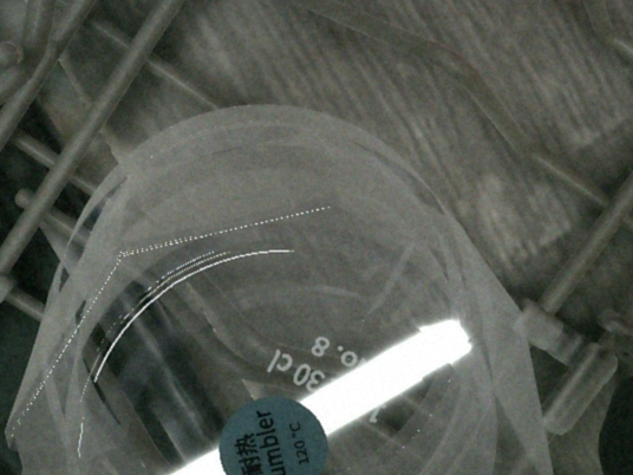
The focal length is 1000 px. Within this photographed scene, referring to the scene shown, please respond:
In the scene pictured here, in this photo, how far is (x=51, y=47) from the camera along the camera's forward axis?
188mm

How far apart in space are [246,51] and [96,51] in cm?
3.2

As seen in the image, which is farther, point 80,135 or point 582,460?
point 582,460

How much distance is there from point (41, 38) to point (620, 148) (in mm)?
130

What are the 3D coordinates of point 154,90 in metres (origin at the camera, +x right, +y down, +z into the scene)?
(-0.035, -0.032, 0.214)

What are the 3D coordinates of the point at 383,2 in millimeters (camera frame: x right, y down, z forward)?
(14, -50, 214)

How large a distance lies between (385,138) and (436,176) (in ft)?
0.045

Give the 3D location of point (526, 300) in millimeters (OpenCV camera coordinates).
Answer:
(45, 14, 217)

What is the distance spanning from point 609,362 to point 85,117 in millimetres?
120

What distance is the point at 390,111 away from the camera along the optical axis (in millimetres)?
217

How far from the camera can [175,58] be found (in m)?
0.214

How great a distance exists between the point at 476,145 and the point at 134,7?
0.259 ft

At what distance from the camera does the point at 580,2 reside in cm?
21.6

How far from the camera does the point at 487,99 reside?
0.179m

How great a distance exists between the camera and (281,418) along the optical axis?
0.120 meters

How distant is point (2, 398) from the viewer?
0.220 metres

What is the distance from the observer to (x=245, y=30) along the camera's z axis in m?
0.213

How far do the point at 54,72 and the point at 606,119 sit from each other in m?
0.137

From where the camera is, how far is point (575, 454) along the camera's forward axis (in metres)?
0.228
